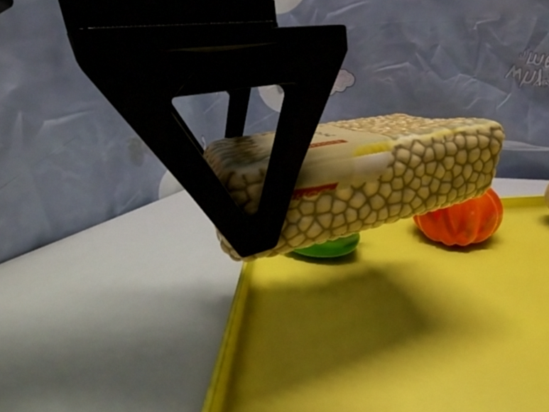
Which would the camera see as farther away: the spot at <494, 322> or the spot at <263, 187>?
A: the spot at <494, 322> B: the spot at <263, 187>
Answer: A
Okay, the spot at <154, 183> versus the spot at <334, 112>: which one's closer to the camera?
A: the spot at <154, 183> B: the spot at <334, 112>
Answer: A
The spot at <271, 400> and the spot at <433, 309>: which is further from the camera?
A: the spot at <433, 309> B: the spot at <271, 400>
Answer: A
